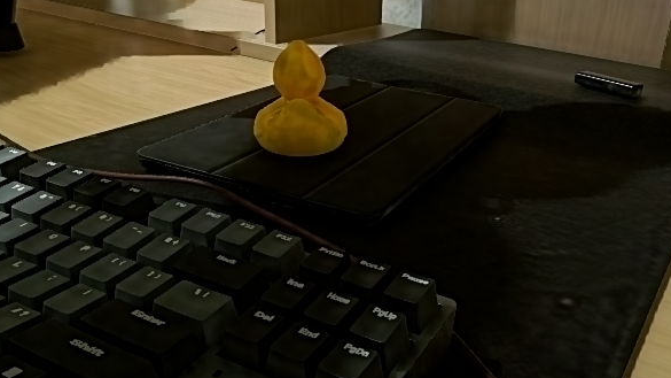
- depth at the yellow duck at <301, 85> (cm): 42.9
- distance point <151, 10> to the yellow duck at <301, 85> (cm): 58.0
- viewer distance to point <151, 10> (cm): 93.5
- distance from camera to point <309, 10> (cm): 79.7
